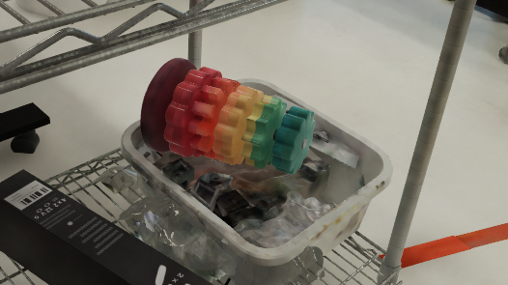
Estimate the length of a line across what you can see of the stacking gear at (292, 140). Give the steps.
Physical span ~ 10.1 cm
Endpoints: (282, 171), (303, 108)
Span in the image = sqrt((303 - 282)**2 + (171 - 108)**2) = 66 px
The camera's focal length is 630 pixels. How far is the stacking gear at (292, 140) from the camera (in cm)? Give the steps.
Distance from the camera = focal length * physical span / span in the image = 630 * 10.1 / 66 = 96.4 cm
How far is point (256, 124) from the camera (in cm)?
91.2
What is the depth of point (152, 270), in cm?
79.8
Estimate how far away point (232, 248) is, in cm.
82.5
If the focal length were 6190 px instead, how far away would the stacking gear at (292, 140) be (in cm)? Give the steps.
Distance from the camera = focal length * physical span / span in the image = 6190 * 10.1 / 66 = 947.3 cm
